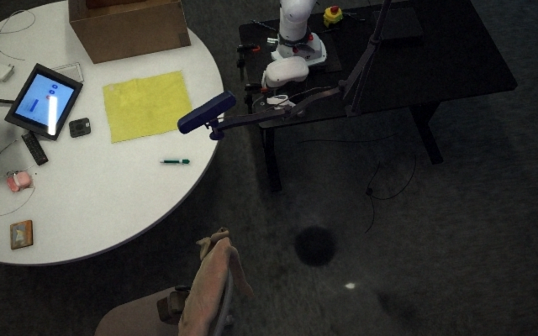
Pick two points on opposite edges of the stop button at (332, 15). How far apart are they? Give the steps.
Real span ≈ 9.8 cm
Endpoints: (332, 6), (332, 28)
Apparent span = 28 - 6 = 22 px
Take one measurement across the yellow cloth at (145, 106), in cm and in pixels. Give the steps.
Real span ≈ 36.2 cm
Endpoints: (106, 114), (189, 98)
Apparent span = sqrt((189 - 106)^2 + (114 - 98)^2) = 85 px
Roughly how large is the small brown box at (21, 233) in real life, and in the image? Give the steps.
Real span ≈ 10.2 cm
Endpoints: (21, 221), (22, 247)
Apparent span = sqrt((22 - 21)^2 + (247 - 221)^2) = 26 px
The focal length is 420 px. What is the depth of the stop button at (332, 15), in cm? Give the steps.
Distance from the camera = focal length * real span / apparent span = 420 * 9.8 / 22 = 187.1 cm
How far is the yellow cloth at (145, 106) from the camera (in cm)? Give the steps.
Distance from the camera = focal length * real span / apparent span = 420 * 36.2 / 85 = 178.9 cm
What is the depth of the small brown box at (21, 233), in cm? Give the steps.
Distance from the camera = focal length * real span / apparent span = 420 * 10.2 / 26 = 164.8 cm
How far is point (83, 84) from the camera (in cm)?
192.5
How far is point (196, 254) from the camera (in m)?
2.302
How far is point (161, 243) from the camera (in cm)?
233.2
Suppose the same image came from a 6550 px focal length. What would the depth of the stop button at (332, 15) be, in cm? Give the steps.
Distance from the camera = focal length * real span / apparent span = 6550 * 9.8 / 22 = 2917.7 cm
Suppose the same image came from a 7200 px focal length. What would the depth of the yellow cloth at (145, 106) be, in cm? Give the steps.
Distance from the camera = focal length * real span / apparent span = 7200 * 36.2 / 85 = 3066.4 cm
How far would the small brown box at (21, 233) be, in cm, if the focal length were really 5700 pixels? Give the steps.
Distance from the camera = focal length * real span / apparent span = 5700 * 10.2 / 26 = 2236.2 cm
